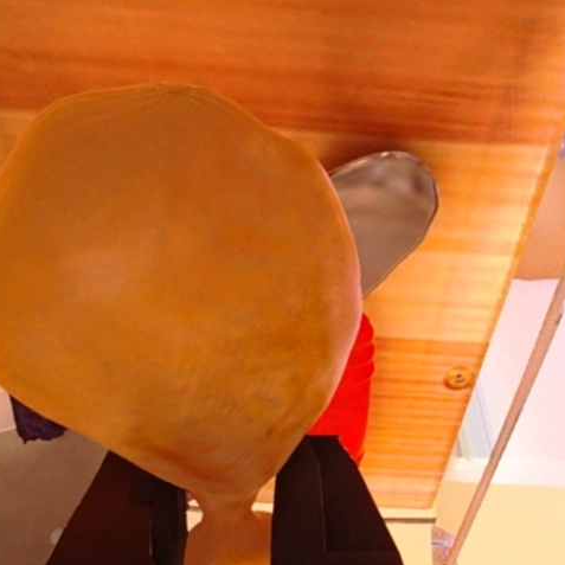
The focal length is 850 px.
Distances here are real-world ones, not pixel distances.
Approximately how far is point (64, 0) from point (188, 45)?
2.5cm

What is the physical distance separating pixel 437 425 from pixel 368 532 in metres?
0.129

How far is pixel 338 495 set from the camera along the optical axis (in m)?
0.130

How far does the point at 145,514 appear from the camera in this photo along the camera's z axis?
0.403ft

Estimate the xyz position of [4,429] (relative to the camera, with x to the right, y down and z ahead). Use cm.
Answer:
(-7.7, 4.0, 23.2)

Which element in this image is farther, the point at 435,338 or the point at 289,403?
the point at 435,338

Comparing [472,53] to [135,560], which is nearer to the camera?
[135,560]

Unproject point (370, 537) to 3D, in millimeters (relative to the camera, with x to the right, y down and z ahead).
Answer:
(13, 37, 121)

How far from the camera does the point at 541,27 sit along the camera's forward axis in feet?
0.556

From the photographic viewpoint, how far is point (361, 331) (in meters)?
0.209

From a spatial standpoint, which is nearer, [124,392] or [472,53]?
[124,392]

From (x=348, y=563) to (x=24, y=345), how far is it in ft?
0.179

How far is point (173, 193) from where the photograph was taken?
0.292 feet

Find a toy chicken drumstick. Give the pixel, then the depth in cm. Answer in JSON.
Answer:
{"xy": [177, 249], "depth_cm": 8.9}

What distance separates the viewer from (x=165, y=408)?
9.7 cm

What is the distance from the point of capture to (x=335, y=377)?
0.116 meters

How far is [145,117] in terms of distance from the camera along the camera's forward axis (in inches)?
3.64
